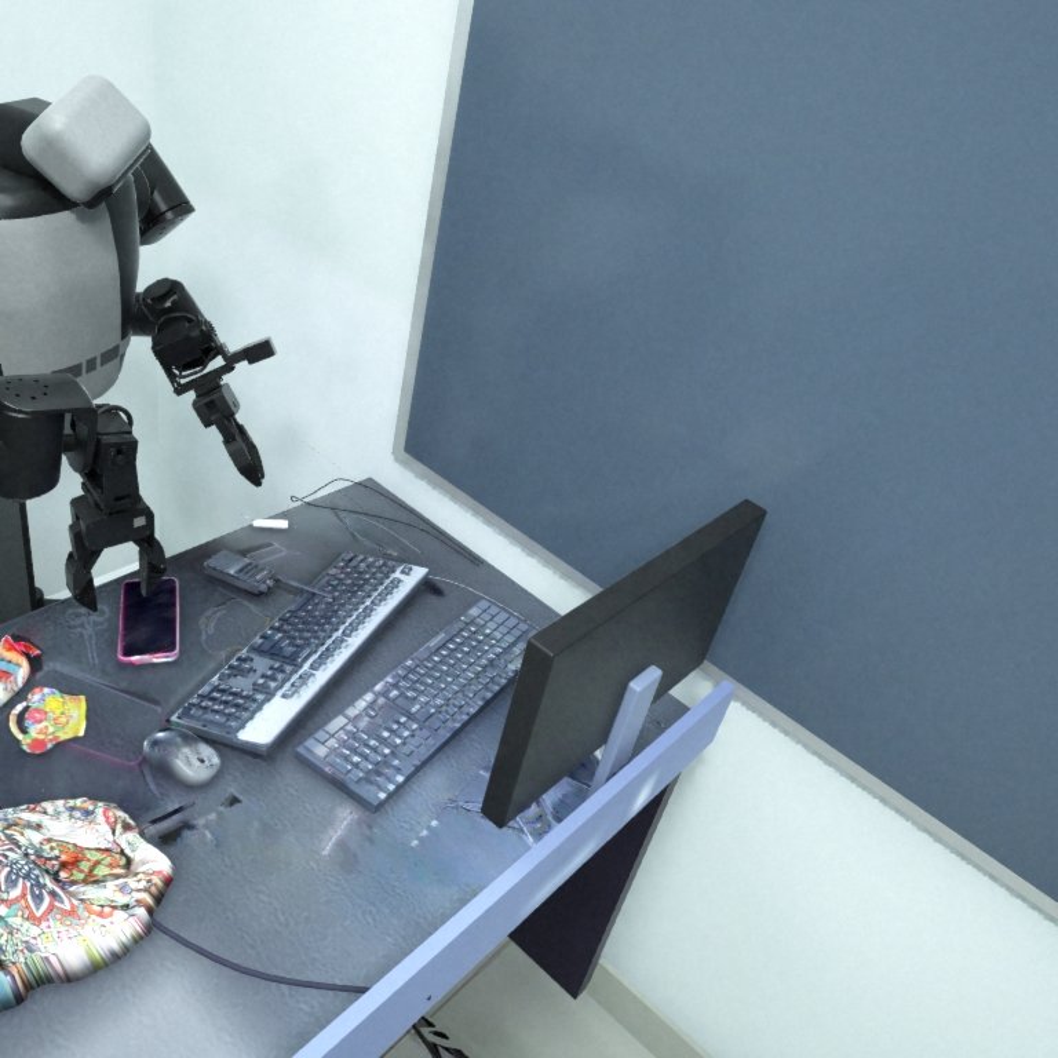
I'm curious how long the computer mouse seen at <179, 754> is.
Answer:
close to 10 cm
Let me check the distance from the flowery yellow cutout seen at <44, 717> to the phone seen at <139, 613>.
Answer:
It comes to 22 cm.
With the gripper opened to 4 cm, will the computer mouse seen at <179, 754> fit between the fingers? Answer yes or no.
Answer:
No
